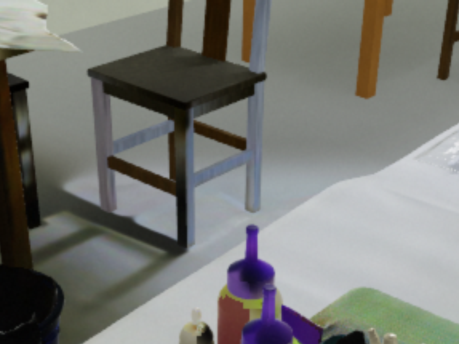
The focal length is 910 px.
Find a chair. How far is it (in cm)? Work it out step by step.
Position in the image: (138, 79)
Edge pixels: (94, 116), (261, 125)
Apparent size = √((261 - 94)² + (125 - 116)²) = 167 px
True size ≈ 48.0 cm
Distance = focal length · true size / apparent size = 910 · 48.0 / 167 = 261.6 cm
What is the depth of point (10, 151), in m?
1.970
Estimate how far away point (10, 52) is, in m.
1.787
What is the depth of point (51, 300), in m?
1.928
